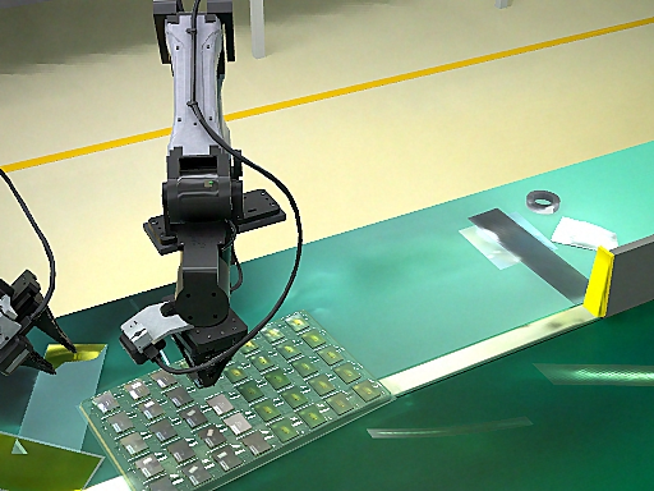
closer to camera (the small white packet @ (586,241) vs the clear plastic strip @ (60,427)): The clear plastic strip
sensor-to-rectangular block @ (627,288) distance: 1281 mm
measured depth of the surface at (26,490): 1037 mm
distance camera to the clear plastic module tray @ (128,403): 1139 mm
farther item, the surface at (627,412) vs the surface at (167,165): The surface at (627,412)
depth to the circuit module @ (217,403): 1137 mm
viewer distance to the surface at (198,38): 1056 mm
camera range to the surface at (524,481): 1057 mm
